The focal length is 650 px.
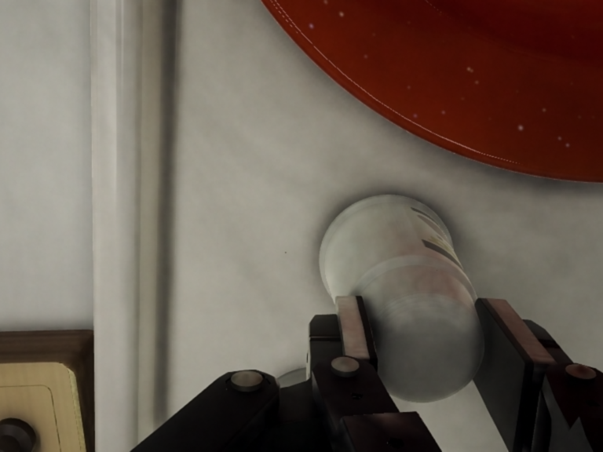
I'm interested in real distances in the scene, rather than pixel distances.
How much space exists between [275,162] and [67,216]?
76mm

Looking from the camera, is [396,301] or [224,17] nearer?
[396,301]

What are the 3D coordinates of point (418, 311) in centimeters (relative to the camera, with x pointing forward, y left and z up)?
(15.1, -2.7, -2.0)

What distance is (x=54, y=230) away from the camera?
226 millimetres

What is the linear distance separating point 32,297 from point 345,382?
0.513ft

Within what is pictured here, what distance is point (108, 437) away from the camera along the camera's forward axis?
213 millimetres

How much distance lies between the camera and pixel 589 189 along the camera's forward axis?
21.8cm

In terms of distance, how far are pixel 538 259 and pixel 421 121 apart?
72 millimetres

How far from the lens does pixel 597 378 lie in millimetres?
124

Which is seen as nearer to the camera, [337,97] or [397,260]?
[397,260]

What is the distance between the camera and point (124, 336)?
204 mm

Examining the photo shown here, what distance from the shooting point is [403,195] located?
0.716 ft

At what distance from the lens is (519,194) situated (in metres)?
0.218

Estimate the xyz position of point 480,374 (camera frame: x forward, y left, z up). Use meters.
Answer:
(0.161, -0.044, -0.036)

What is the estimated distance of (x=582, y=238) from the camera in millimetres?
223
